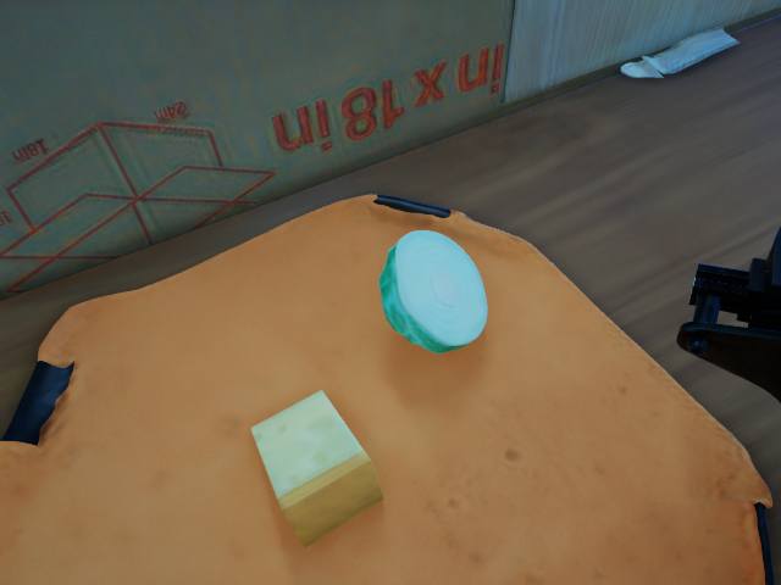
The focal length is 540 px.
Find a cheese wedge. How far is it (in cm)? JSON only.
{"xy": [322, 479], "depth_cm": 20.1}
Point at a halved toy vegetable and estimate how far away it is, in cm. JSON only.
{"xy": [439, 300], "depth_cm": 23.9}
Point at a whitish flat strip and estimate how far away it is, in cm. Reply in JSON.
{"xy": [679, 60], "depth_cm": 39.1}
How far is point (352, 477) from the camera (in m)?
0.204
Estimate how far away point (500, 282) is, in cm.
28.7
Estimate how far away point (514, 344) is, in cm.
26.7
